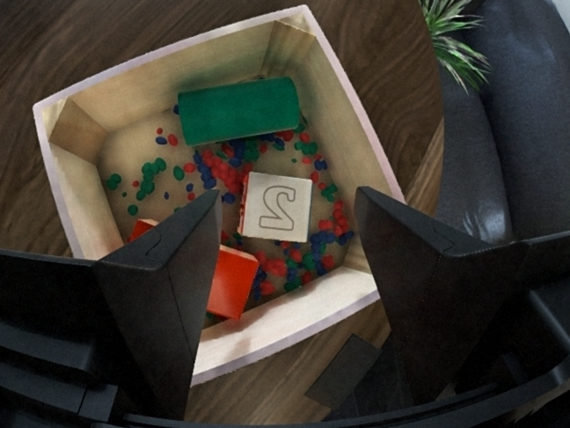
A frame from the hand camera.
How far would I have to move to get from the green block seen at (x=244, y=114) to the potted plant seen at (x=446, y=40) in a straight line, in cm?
91.9 centimetres
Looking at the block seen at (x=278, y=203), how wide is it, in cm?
3.5 centimetres
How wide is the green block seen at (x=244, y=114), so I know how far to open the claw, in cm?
2.8 centimetres
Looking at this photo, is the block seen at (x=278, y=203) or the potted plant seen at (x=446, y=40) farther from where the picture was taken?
The potted plant
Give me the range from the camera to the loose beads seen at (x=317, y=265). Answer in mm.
171 millimetres
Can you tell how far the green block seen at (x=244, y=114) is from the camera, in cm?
15.4 centimetres
